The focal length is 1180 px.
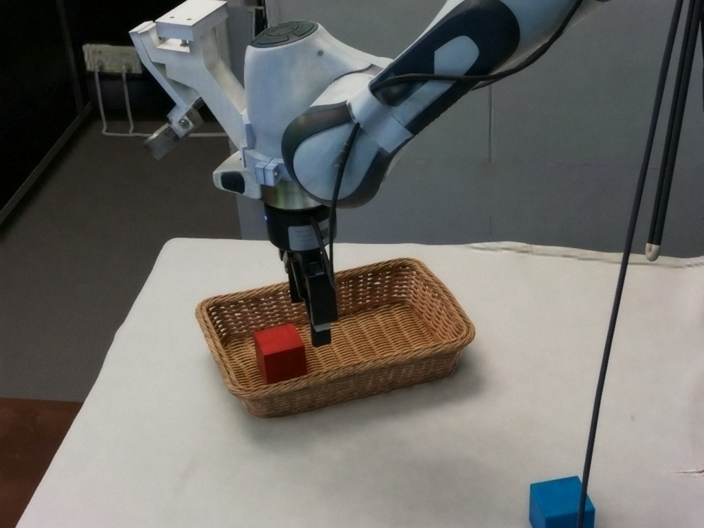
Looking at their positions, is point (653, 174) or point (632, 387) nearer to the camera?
point (632, 387)

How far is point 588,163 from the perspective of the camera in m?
2.187

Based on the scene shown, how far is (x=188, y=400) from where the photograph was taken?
4.544ft

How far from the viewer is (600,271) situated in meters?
1.561

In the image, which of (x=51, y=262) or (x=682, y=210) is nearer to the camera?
(x=682, y=210)

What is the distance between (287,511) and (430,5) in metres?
1.126

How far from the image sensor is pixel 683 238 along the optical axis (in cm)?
224.1

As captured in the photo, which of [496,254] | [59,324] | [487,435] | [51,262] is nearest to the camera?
[487,435]

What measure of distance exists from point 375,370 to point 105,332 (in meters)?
1.611

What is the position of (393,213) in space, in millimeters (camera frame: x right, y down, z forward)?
(81, -99, 2310)

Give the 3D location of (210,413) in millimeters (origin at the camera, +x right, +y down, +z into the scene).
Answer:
(-164, 172, 1362)

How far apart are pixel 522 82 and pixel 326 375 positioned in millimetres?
986

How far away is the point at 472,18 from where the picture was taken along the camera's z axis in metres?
0.966

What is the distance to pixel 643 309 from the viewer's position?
148.9 cm

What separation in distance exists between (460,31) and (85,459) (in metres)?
0.653

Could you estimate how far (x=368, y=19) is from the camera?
2.103m

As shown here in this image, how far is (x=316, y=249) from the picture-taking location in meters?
1.235
